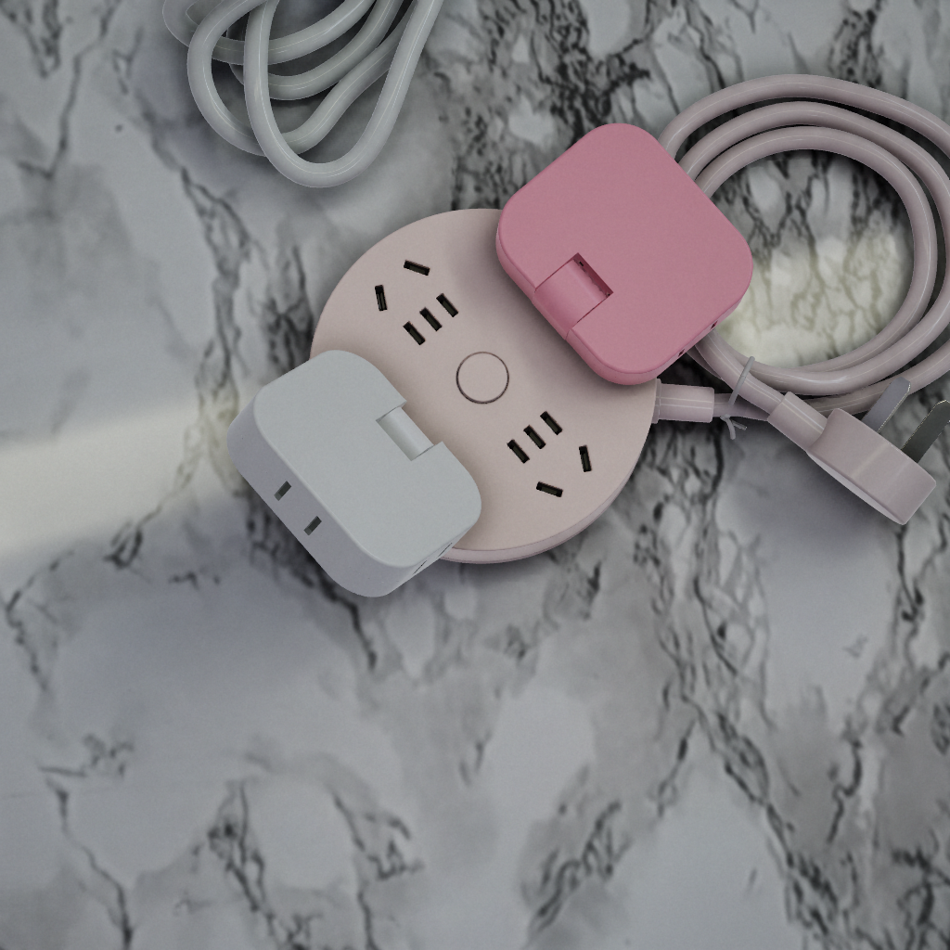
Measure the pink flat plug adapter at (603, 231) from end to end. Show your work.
Actual span ~ 6.7 cm
Opposite edges: (546, 167), (700, 340)
Span in pixels = sqrt((700 - 546)**2 + (340 - 167)**2) = 232 px
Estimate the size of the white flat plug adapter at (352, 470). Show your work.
Actual span ~ 6.7 cm
Opposite edges: (274, 380), (432, 563)
Span in pixels = sqrt((432 - 274)**2 + (563 - 380)**2) = 242 px
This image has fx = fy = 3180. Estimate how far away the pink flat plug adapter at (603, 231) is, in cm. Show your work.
Depth = focal length * actual span / span in pixels = 3180 * 6.7 / 232 = 91.8 cm
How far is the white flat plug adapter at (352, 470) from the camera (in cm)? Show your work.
Depth = focal length * actual span / span in pixels = 3180 * 6.7 / 242 = 88.0 cm
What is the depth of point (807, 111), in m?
0.954
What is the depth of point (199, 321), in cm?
94.9
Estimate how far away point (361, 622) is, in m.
0.936
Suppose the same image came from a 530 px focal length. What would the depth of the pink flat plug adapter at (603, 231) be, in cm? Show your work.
Depth = focal length * actual span / span in pixels = 530 * 6.7 / 232 = 15.3 cm
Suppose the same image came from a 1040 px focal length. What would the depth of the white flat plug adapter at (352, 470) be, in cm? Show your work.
Depth = focal length * actual span / span in pixels = 1040 * 6.7 / 242 = 28.8 cm
